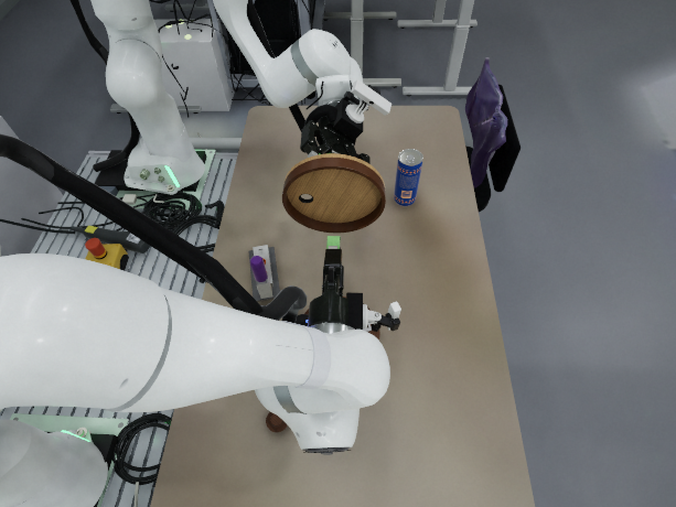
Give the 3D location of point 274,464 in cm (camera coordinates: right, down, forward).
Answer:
(-10.5, 34.6, 71.1)

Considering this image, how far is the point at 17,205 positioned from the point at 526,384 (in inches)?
74.99

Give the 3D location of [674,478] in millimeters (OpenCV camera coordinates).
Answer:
(1117, 749, 1457)

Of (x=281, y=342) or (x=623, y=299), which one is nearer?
(x=281, y=342)

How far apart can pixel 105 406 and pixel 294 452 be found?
17.92 inches

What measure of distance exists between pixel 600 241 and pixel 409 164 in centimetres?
154.0

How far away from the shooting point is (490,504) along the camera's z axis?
672 mm

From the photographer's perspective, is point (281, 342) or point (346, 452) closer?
point (281, 342)

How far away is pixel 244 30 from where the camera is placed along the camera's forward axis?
840 millimetres

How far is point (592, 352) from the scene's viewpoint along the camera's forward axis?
5.641 feet

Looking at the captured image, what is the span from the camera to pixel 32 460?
2.036 ft

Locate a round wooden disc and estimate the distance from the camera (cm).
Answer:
(343, 183), 73.1 cm

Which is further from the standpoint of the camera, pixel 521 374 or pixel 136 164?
pixel 521 374

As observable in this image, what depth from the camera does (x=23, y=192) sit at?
1459 millimetres

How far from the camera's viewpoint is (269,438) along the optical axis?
28.94 inches

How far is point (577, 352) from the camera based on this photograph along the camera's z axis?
67.74 inches

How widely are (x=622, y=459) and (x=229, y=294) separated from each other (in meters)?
1.647

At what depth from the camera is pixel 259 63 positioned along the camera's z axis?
87.1 centimetres
